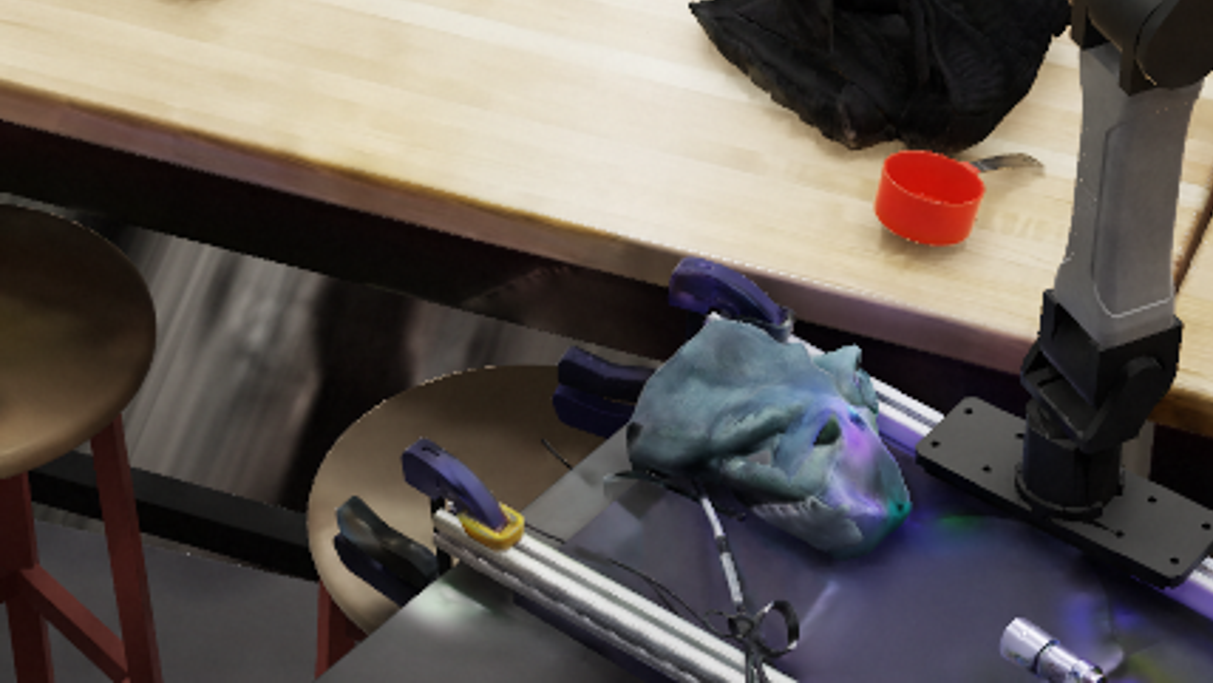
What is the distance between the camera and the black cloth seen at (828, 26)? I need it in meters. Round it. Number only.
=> 2.7
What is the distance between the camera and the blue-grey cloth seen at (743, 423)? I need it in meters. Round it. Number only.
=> 2.4
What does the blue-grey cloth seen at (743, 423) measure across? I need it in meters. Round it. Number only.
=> 0.2
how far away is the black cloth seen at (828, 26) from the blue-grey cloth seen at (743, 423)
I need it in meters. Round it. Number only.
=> 0.4
